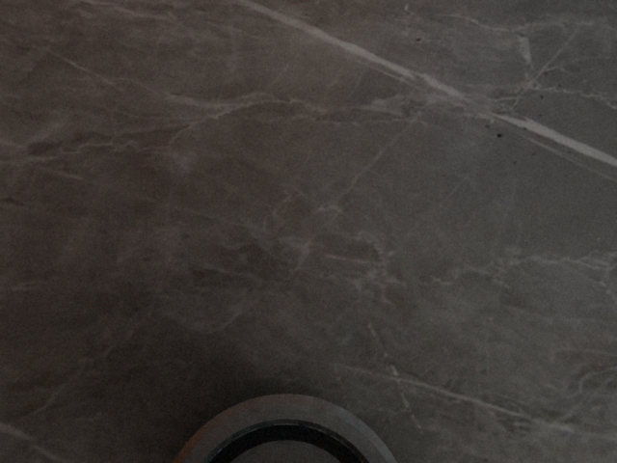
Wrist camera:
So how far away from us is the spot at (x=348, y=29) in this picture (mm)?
I'd say 234 millimeters.

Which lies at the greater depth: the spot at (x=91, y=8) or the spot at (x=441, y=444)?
the spot at (x=91, y=8)

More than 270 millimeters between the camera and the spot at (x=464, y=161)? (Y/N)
N

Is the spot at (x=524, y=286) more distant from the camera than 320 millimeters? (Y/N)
N

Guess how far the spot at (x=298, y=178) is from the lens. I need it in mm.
About 210 millimeters from the camera.

